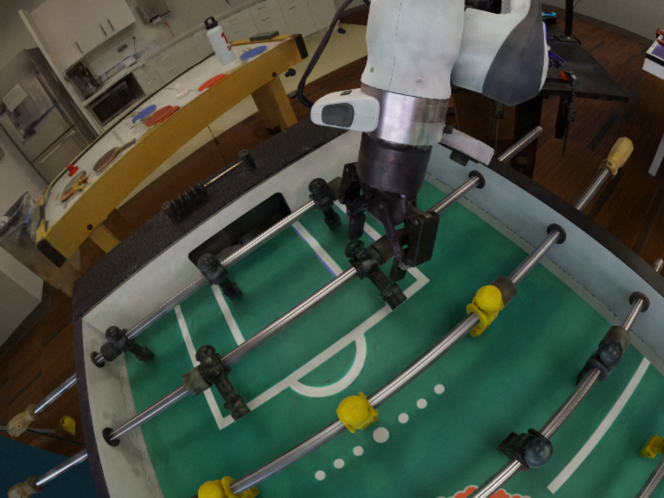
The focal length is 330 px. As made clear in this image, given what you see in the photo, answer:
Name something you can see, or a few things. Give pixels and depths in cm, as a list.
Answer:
- goalie foosball stick [322,194]: 50.3 cm

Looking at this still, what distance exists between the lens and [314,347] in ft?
1.49

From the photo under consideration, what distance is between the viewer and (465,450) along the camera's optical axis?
0.32 m

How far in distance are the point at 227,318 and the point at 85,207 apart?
40.27 inches

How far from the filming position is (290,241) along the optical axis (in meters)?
0.59

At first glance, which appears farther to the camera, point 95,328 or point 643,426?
point 95,328

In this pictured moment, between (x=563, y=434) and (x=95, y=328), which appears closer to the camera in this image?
(x=563, y=434)

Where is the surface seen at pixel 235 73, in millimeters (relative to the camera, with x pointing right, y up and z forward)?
(-444, 806, 1325)

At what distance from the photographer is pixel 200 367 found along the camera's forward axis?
37.8 cm

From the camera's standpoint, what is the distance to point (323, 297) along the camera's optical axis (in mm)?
410

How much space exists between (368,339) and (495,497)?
0.27 metres

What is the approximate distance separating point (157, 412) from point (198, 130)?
127.0 centimetres

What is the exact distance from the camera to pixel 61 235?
1.02m

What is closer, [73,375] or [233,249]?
[73,375]

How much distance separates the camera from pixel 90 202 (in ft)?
3.52

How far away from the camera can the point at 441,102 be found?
0.26 metres

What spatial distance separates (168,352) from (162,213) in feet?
0.85

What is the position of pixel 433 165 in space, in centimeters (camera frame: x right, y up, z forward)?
(17.8, 14.7, 54.7)
